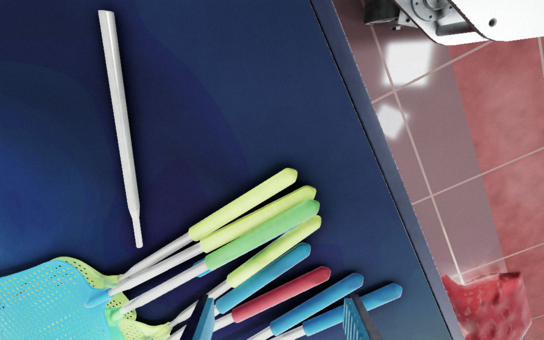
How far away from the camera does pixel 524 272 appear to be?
1134 millimetres

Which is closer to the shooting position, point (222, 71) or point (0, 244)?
point (222, 71)

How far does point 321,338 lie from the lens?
0.267 meters

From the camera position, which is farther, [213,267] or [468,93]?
[468,93]

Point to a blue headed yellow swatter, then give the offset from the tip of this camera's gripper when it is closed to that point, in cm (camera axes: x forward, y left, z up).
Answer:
(94,299), offset (7.8, 14.4, -3.2)

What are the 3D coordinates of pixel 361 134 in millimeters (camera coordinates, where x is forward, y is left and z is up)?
(188, -62, 25)

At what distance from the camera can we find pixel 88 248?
22.5cm

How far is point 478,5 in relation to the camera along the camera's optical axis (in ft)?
1.361

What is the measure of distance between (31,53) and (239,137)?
0.139m

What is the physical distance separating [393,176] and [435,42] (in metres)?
0.522

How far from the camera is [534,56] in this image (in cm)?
81.5

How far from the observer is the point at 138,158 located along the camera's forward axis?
0.195 metres

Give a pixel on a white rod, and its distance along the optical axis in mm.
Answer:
[109,26], 156 mm

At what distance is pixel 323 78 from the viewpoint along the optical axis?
174mm

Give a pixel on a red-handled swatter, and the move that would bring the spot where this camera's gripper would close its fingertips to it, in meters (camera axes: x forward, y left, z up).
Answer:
(323,274), offset (0.086, -0.038, -0.015)

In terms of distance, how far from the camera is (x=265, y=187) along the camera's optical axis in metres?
0.192

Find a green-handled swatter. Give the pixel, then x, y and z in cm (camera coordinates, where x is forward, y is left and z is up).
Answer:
(272, 225), at (19.0, 0.0, -3.9)

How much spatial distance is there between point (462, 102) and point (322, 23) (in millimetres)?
922

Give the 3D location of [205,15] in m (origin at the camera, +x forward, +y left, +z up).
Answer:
(0.160, 0.039, 0.092)

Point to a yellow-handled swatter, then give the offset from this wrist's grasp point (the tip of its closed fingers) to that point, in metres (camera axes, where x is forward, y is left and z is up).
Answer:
(233, 277), offset (0.088, 0.036, -0.018)

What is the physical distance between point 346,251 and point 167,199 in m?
0.151
